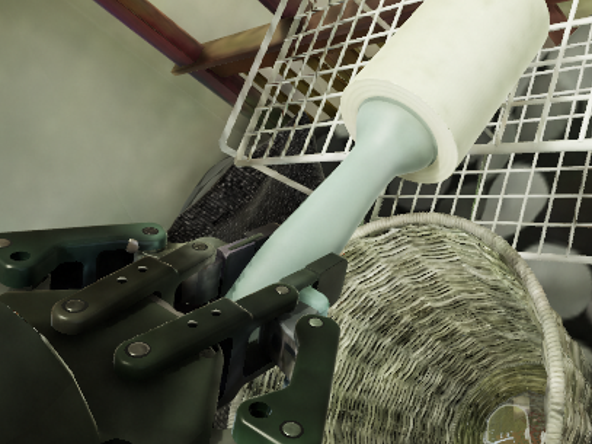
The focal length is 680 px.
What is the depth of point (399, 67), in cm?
29.0
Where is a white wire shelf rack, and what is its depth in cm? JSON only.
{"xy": [562, 258], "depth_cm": 56.4}
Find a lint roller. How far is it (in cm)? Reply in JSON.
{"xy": [492, 40], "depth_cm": 30.9}
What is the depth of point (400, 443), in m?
0.667
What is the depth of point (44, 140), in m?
1.322
